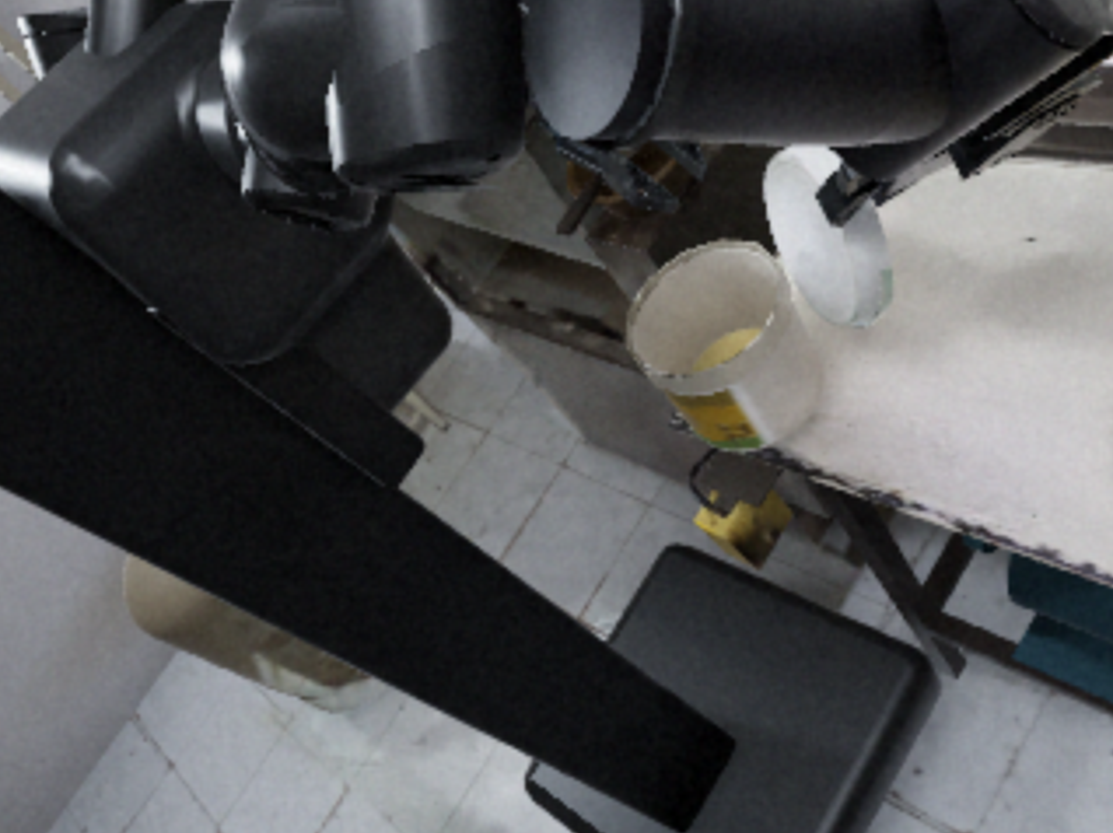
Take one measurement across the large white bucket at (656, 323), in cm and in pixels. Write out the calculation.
Real size ≈ 20.1 cm
Opposite edges: (668, 264), (799, 426)
Size in the image = √((799 - 668)² + (426 - 264)²) = 208 px
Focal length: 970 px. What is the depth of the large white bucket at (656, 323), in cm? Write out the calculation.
Distance = focal length × real size / size in the image = 970 × 20.1 / 208 = 93.7 cm
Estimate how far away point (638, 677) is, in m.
1.36
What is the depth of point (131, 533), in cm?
79.4
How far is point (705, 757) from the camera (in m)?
1.56
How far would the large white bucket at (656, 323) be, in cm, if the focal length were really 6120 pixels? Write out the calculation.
Distance = focal length × real size / size in the image = 6120 × 20.1 / 208 = 591.4 cm
